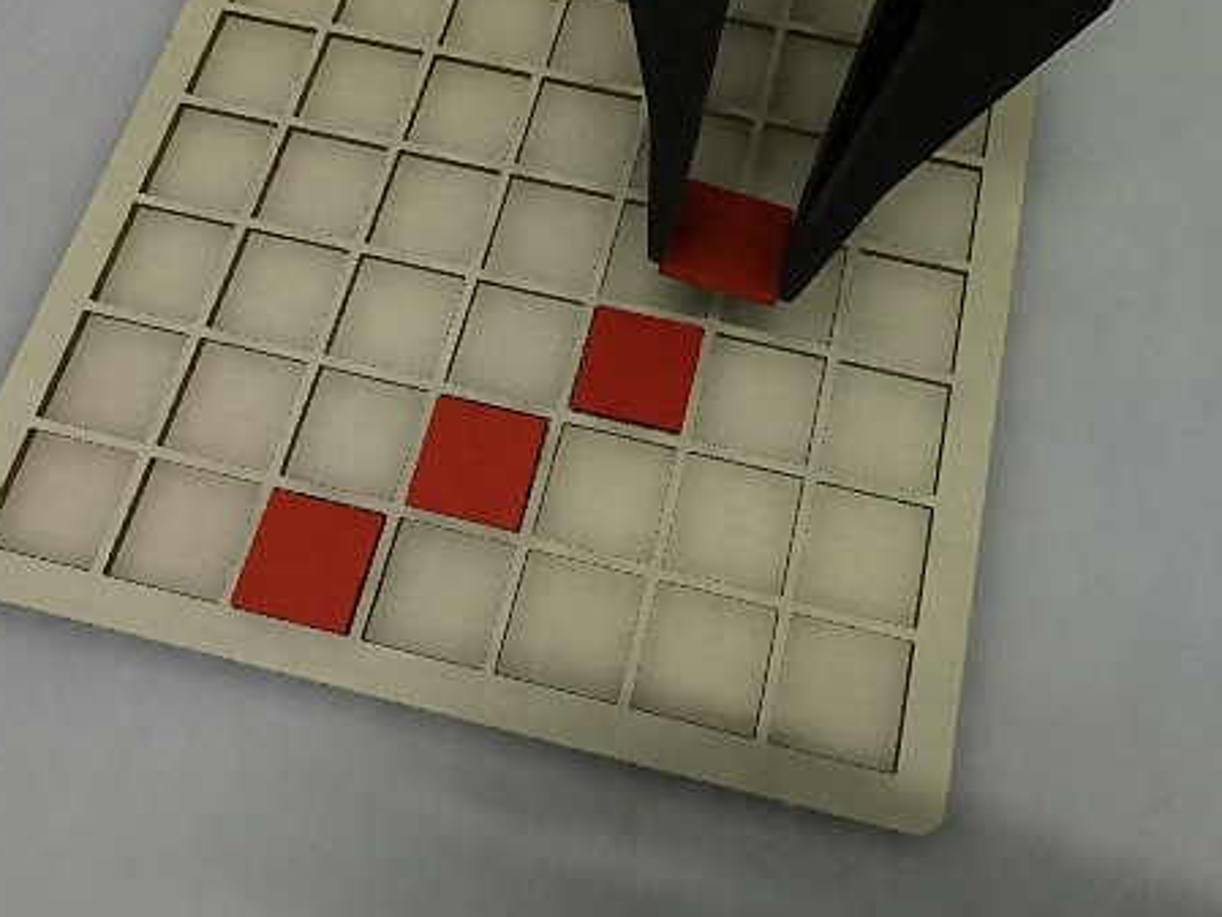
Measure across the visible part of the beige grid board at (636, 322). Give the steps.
Real size ≈ 22.4 cm
Edge pixels: (98, 184), (995, 414)
Size in pixels = √((995 − 98)² + (414 − 184)²) = 926 px
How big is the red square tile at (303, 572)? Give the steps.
Real size ≈ 2.5 cm
Edge pixels: (288, 619), (327, 503)
Size in pixels = √((327 − 288)² + (619 − 503)²) = 122 px
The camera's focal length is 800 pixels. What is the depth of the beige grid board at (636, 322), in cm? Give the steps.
Distance = focal length × real size / size in pixels = 800 × 22.4 / 926 = 19.4 cm
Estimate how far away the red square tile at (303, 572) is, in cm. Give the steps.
Distance = focal length × real size / size in pixels = 800 × 2.5 / 122 = 16.4 cm
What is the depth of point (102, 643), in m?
0.177
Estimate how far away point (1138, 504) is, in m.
0.187
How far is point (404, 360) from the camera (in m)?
0.190
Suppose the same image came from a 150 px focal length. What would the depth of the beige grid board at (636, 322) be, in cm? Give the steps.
Distance = focal length × real size / size in pixels = 150 × 22.4 / 926 = 3.6 cm
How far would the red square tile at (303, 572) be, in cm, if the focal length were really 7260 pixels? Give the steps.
Distance = focal length × real size / size in pixels = 7260 × 2.5 / 122 = 148.8 cm
